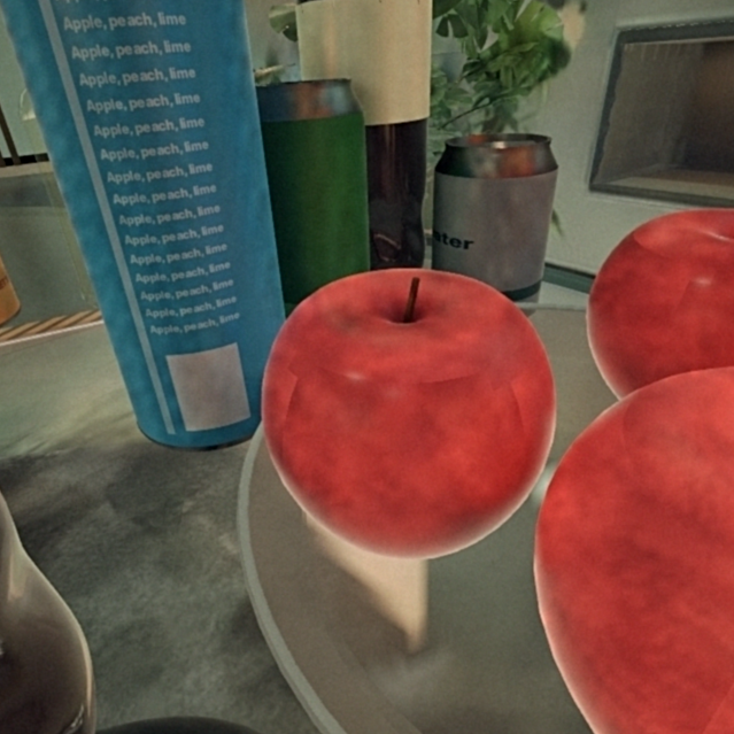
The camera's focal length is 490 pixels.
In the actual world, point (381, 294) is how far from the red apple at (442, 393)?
In the real scene, point (381, 294) and the red apple at (442, 393) are separated by 1.5 inches, point to point.

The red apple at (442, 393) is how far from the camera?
In this image, the depth of the red apple at (442, 393) is roughly 3.9 inches.

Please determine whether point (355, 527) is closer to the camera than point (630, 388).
Yes.

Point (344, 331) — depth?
Seen from the camera, point (344, 331) lies at a depth of 4.3 inches.

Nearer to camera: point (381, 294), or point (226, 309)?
Comparing point (381, 294) and point (226, 309), the smaller distance from the camera belongs to point (381, 294).

